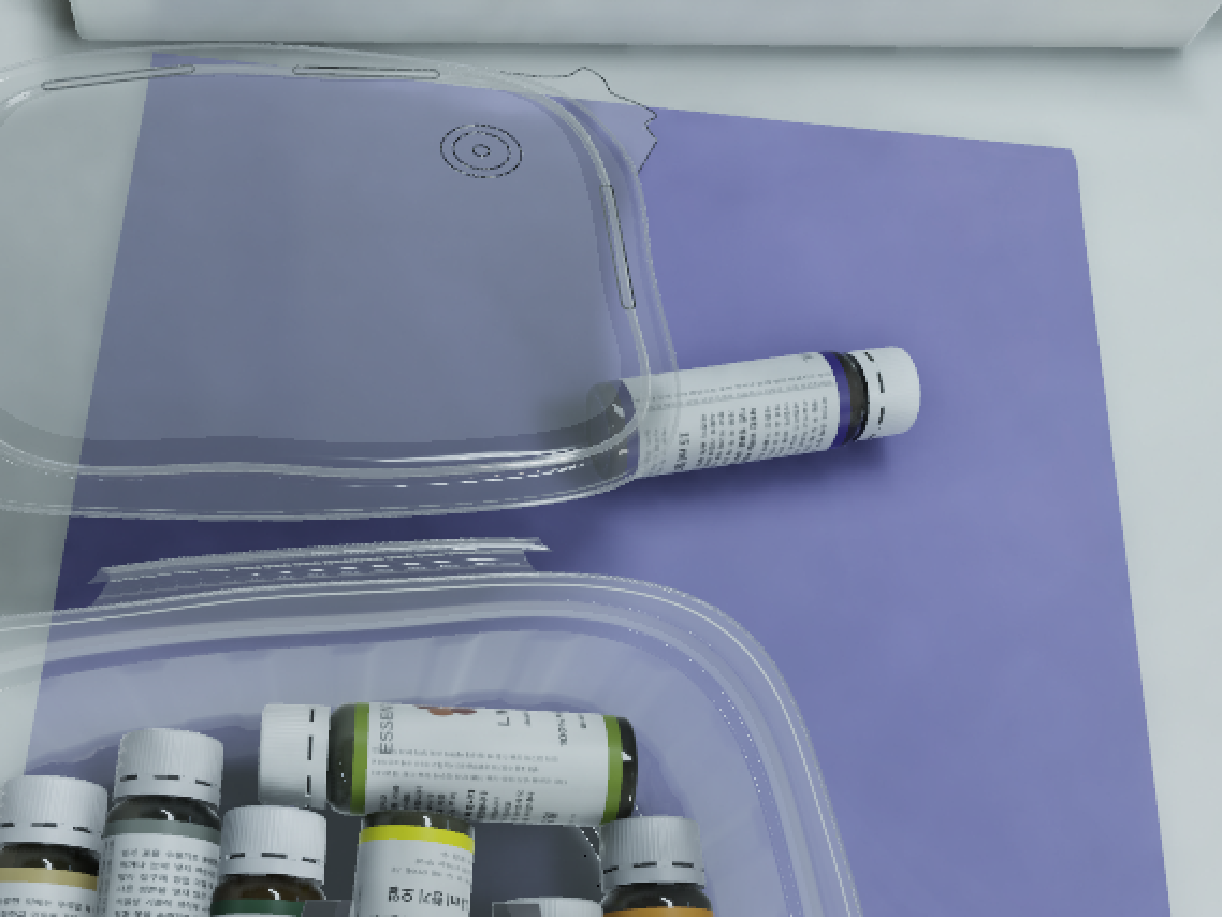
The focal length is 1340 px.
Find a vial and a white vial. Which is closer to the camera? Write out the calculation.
Vial: at (477, 761), depth ≈ 27.3 cm
White vial: at (774, 426), depth ≈ 31.3 cm
Compare the depths: 27.3 < 31.3
Closer: vial
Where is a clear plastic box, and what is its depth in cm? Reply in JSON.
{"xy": [222, 344], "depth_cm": 29.2}
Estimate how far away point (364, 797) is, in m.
0.27
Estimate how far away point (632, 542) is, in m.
0.32
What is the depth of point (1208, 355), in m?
0.36
